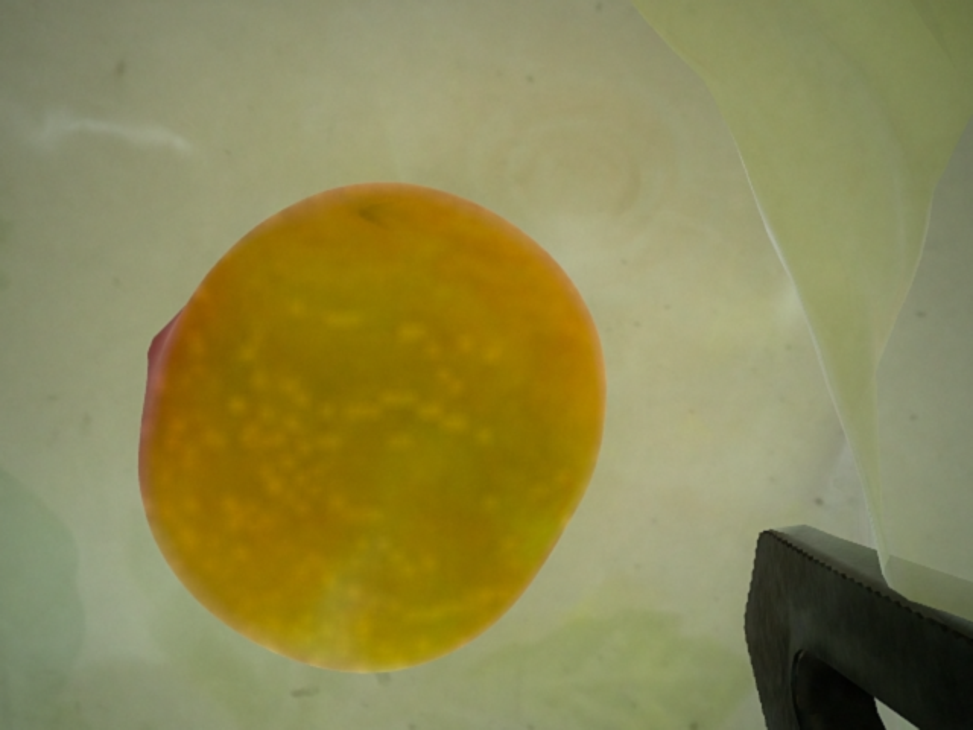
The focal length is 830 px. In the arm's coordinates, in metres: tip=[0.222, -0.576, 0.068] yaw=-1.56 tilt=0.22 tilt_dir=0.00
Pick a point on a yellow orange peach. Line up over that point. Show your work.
Yellow orange peach: pixel (307, 455)
Spot straight below the gripper: (344, 566)
Error right in the picture ≈ -0.004 m
Error up in the picture ≈ 0.012 m
Picture right, in the arm's axes = (cos(yaw), sin(yaw)) = (cos(-1.56), sin(-1.56)) = (0.011, -1.000)
Picture up, in the arm's axes = (-sin(yaw), cos(yaw)) = (1.000, 0.011)
Move = error right * picture right + error up * picture up = -0.004 * (0.011, -1.000) + 0.012 * (1.000, 0.011) = (0.012, 0.004) m
Goal = tip + move = (0.222, -0.576) + (0.012, 0.004) = (0.234, -0.572) m
Length of the move = sqrt(0.012^2 + 0.004^2) = 0.013 m
Lined up before the move (within 0.02 m)? 0.013 < 0.02, so yes
